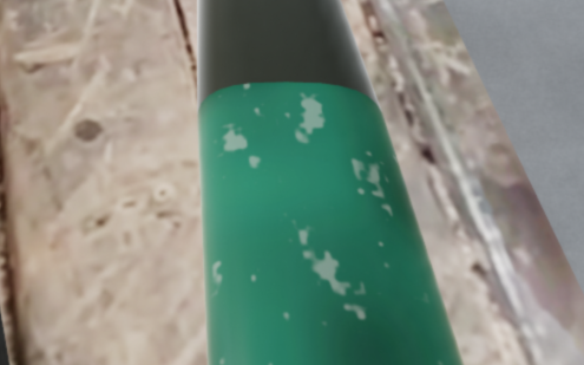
What distance separates pixel 506,26 from the camera? Measure in centimetres. Roughly is fine. Answer in JSON.
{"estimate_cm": 69}

What distance separates pixel 294,98 from the camera? Measure in centimetres. Roughly is fine. Answer in JSON.
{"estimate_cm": 14}

What distance separates pixel 299,110 from the camera? Measure in centimetres. Roughly is fine. Answer in JSON.
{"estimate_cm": 14}

What distance separates pixel 247,289 from the camera? Measure in centimetres. Roughly is fine. Answer in JSON.
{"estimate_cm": 12}

